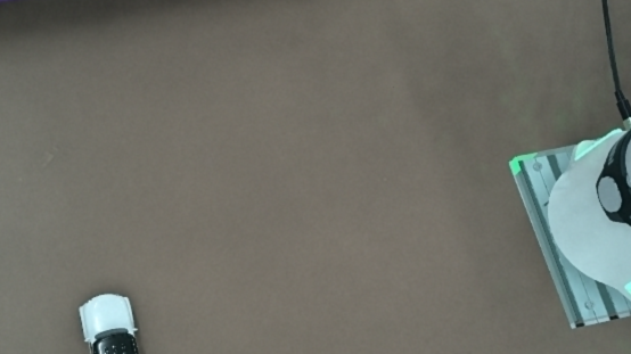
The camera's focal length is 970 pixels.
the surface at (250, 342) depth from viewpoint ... 97.1 cm
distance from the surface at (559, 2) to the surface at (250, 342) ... 57.2 cm
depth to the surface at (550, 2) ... 120.4 cm
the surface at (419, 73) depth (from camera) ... 113.1 cm
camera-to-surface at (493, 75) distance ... 114.8 cm
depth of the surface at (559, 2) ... 120.7 cm
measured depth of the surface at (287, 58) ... 110.6 cm
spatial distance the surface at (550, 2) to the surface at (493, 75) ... 13.4 cm
